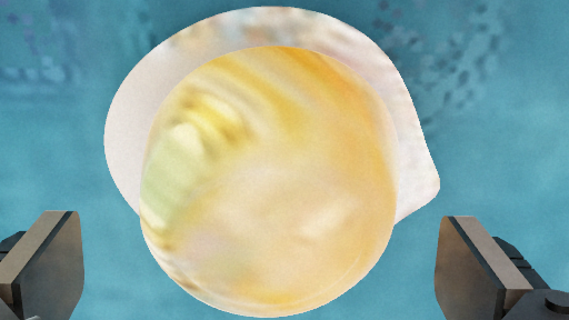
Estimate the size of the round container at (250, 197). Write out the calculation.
Real size: about 8.3 cm
Edge pixels: (201, 20), (342, 293)
Size in pixels = sqrt((342 - 201)^2 + (293 - 20)^2) = 307 px
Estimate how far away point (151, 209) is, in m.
0.15
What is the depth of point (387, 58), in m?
0.18
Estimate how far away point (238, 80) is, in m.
0.16
